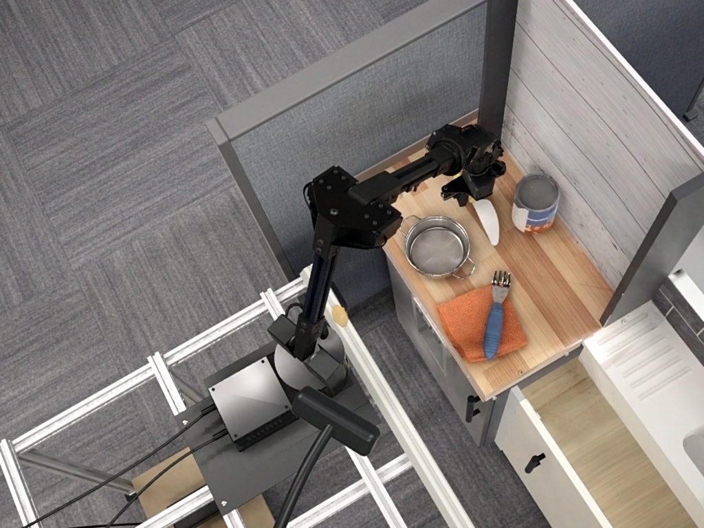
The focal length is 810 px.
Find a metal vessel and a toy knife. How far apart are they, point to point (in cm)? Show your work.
Metal vessel: at (438, 242), depth ≈ 123.4 cm
Toy knife: at (488, 218), depth ≈ 120.9 cm
Difference across the image ≈ 8.0 cm
Depth difference = 123.4 − 120.9 = 2.5 cm
Straight-line distance = √(difference across the image² + depth difference²) = √(8.0² + 2.5²) = 8.4 cm
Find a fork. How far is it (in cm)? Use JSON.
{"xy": [494, 327], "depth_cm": 115.5}
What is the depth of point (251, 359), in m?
1.20
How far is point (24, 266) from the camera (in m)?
1.98
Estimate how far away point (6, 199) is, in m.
2.06
